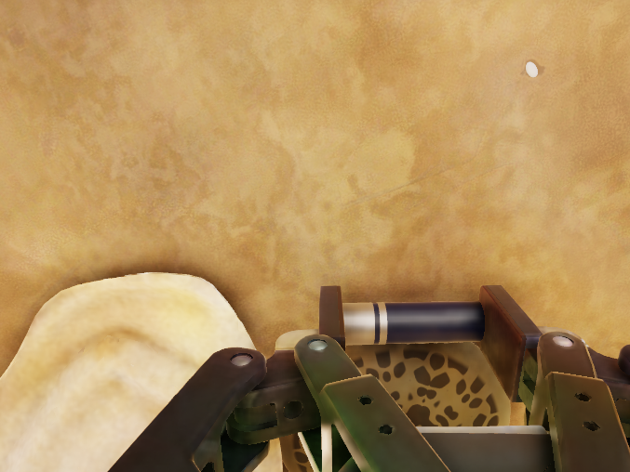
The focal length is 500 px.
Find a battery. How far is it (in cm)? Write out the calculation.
Pixel: (394, 320)
Endpoints: (413, 302), (414, 343)
Apparent span = √((414 - 413)² + (343 - 302)²) = 41 px
True span ≈ 1.4 cm
Distance = focal length · true span / apparent span = 500 · 1.4 / 41 = 17.1 cm
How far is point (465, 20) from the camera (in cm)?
14.9
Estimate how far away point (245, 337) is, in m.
0.17
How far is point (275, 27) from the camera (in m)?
0.15
